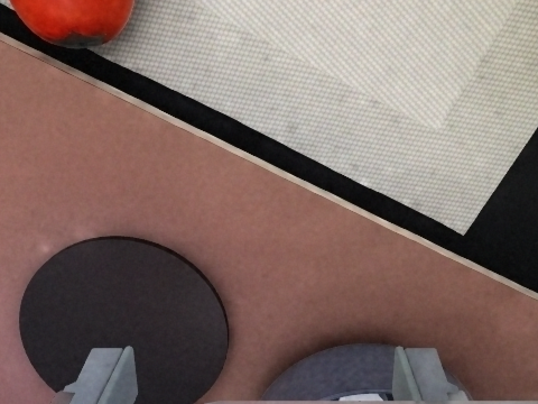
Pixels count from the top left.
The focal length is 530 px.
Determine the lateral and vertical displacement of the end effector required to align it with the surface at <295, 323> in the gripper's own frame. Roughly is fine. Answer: 1 cm right / 4 cm down
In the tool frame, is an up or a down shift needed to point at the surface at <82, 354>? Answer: down
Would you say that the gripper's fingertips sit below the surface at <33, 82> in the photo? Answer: yes
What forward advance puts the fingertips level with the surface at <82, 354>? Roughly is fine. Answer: approximately 8 cm
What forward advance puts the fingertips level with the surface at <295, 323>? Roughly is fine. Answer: approximately 9 cm
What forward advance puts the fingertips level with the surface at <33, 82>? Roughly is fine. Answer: approximately 9 cm
